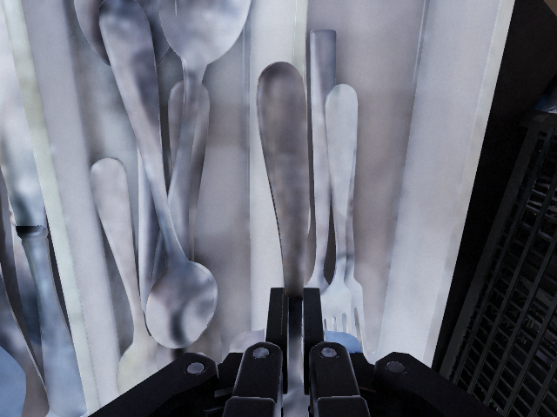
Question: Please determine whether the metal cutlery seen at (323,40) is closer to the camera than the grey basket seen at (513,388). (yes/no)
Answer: yes

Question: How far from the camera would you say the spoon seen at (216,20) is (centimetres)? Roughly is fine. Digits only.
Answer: 18

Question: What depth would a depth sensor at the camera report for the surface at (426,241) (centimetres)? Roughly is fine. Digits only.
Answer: 23

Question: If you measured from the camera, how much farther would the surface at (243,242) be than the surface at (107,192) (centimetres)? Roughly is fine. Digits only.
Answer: 4

